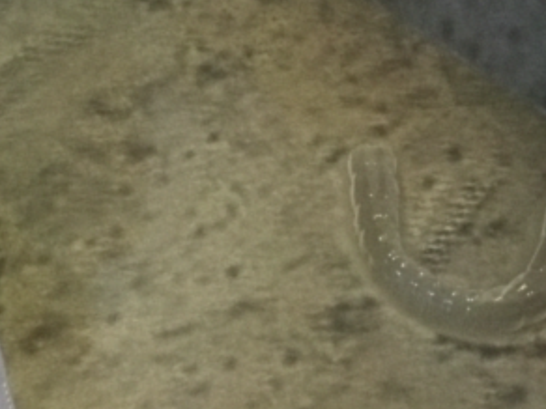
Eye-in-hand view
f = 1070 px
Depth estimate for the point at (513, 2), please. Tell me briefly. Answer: Looks like 13.1 inches.
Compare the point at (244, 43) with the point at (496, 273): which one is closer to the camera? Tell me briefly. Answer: Should be the point at (496, 273).
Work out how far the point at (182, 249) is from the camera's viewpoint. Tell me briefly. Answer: It's about 11.8 inches away.
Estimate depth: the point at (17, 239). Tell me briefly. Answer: 11.8 inches or so.
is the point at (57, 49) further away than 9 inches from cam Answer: yes
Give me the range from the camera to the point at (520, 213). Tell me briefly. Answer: It's about 12.5 inches away.
